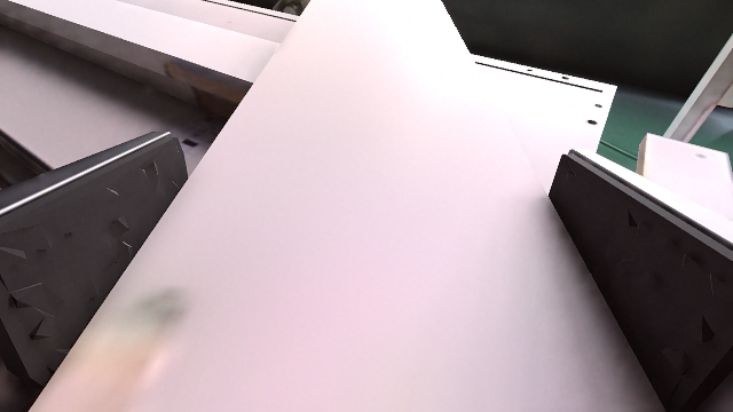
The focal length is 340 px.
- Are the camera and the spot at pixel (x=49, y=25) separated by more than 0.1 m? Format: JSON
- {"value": true}
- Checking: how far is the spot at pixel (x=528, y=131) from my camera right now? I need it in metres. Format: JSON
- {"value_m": 0.235}
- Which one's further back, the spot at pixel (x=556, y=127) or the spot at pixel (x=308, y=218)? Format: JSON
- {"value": "spot at pixel (x=556, y=127)"}
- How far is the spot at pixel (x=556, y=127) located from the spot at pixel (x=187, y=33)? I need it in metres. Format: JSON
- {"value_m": 0.282}
